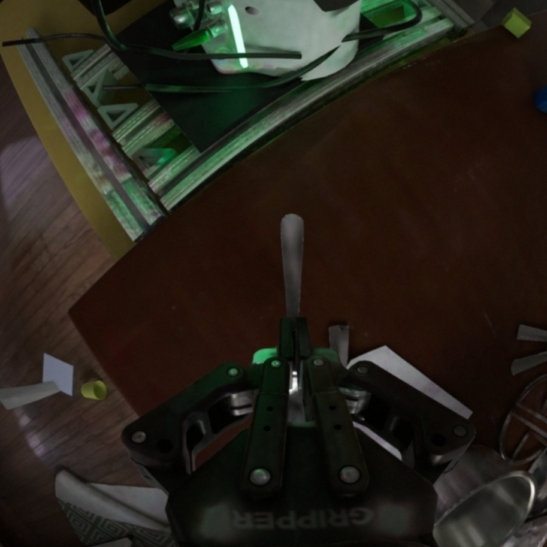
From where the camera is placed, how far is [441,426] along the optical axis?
90mm

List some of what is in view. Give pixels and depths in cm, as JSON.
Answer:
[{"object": "metal utensil", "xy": [525, 363], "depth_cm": 26.8}, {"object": "yellow-green cup", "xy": [98, 392], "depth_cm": 103.0}, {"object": "flat tapered strip", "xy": [28, 392], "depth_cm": 102.5}]

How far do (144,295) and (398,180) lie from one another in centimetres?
25.9

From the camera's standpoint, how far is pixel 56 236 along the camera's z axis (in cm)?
102.1

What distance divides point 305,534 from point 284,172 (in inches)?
10.29

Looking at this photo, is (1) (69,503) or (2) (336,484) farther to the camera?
(1) (69,503)

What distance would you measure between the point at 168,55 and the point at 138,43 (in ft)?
0.332

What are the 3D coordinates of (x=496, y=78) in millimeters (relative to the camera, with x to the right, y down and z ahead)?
(270, -243, 263)

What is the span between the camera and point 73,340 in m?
1.032

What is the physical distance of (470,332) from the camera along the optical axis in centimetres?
27.2

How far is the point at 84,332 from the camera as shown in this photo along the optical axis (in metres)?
0.276

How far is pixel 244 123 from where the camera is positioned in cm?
27.6

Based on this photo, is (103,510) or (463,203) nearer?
(463,203)

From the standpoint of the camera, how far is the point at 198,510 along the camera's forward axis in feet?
0.227

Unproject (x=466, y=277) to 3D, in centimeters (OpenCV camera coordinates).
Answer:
(19.1, 0.3, 27.1)

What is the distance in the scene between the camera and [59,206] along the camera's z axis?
1.018 meters

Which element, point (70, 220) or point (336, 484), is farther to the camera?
point (70, 220)
